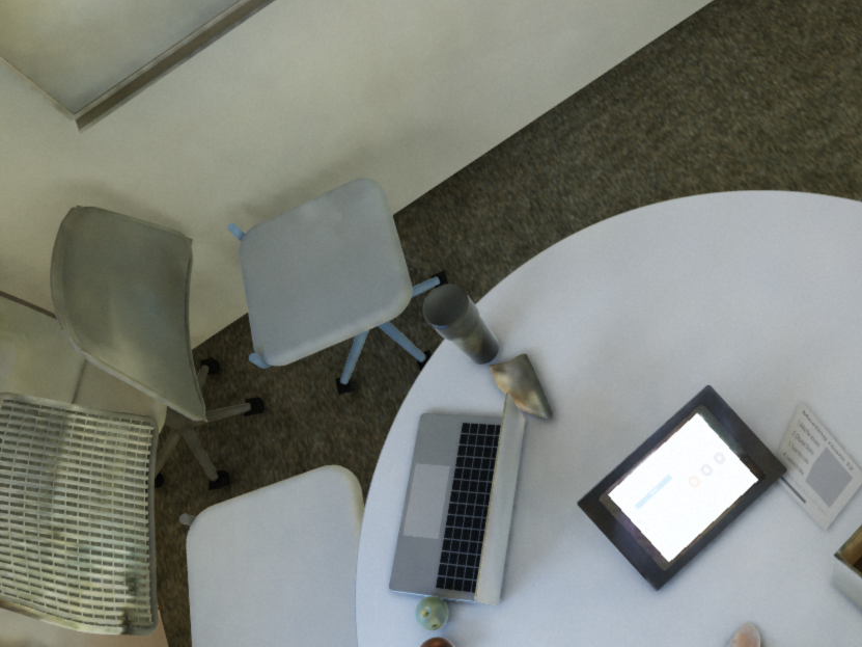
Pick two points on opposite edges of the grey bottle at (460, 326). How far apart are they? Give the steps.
Actual span ≈ 7.7 cm
Endpoints: (448, 339), (478, 309)
Span in the image = √((478 - 448)² + (339 - 309)²) = 42 px
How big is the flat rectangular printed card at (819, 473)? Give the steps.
Actual span ≈ 14.6 cm
Endpoints: (785, 436), (847, 502)
Span in the image = √((847 - 785)² + (502 - 436)²) = 91 px
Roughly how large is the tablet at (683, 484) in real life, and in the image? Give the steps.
Actual span ≈ 30.1 cm
Endpoints: (616, 547), (748, 426)
Span in the image = √((748 - 616)² + (547 - 426)²) = 179 px
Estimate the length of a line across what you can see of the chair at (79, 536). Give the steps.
Actual span ≈ 51.4 cm
Endpoints: (79, 405), (79, 631)
Span in the image = 631 - 405 = 226 px
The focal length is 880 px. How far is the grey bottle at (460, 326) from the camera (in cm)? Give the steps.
Depth = focal length × actual span / span in the image = 880 × 7.7 / 42 = 161.3 cm
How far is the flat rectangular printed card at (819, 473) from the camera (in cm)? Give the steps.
Depth = focal length × actual span / span in the image = 880 × 14.6 / 91 = 141.2 cm
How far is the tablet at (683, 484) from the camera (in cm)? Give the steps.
Depth = focal length × actual span / span in the image = 880 × 30.1 / 179 = 148.0 cm
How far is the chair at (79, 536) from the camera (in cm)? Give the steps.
Depth = focal length × actual span / span in the image = 880 × 51.4 / 226 = 200.1 cm
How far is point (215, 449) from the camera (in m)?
2.71
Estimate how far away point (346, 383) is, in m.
2.60
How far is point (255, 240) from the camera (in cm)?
243.0
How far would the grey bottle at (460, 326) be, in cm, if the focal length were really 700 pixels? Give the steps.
Depth = focal length × actual span / span in the image = 700 × 7.7 / 42 = 128.3 cm
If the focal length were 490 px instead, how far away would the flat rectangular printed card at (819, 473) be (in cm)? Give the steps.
Depth = focal length × actual span / span in the image = 490 × 14.6 / 91 = 78.6 cm
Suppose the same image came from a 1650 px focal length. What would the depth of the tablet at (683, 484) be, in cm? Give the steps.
Depth = focal length × actual span / span in the image = 1650 × 30.1 / 179 = 277.5 cm
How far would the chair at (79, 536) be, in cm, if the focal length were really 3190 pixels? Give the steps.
Depth = focal length × actual span / span in the image = 3190 × 51.4 / 226 = 725.5 cm
